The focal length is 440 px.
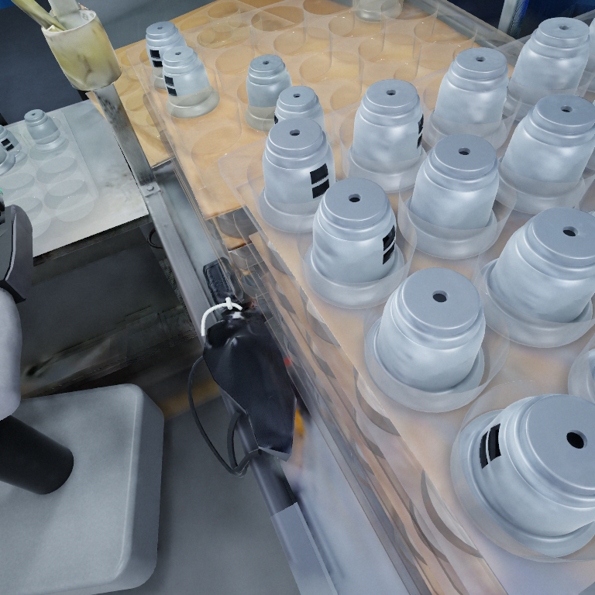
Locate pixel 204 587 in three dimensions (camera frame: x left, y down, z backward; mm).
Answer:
(260, 809, -1222)

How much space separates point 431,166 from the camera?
36.5 centimetres

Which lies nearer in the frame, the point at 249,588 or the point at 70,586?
the point at 70,586

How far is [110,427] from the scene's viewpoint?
1.245 metres

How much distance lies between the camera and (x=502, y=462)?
0.241 meters

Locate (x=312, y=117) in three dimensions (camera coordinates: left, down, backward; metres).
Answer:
(-0.020, -0.238, -0.578)

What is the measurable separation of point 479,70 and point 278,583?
4.267ft

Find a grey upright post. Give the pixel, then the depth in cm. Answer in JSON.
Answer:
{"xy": [132, 141], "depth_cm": 92.9}

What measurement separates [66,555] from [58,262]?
1.330m

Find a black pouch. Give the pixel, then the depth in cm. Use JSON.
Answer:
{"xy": [261, 385], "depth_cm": 63.4}

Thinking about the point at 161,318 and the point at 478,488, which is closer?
the point at 478,488

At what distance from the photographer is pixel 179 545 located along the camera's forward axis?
1.289 metres

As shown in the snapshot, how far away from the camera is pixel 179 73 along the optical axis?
2.206 feet

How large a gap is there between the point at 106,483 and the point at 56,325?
70.6 cm

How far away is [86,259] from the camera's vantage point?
6.530 feet

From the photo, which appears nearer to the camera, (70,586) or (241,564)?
(70,586)

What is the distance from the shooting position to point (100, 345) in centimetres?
153.9

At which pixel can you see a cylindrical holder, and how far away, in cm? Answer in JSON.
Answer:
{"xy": [94, 56], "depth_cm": 72.5}

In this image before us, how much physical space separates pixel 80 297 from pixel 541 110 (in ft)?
5.476

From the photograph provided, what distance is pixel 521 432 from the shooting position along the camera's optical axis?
9.20 inches
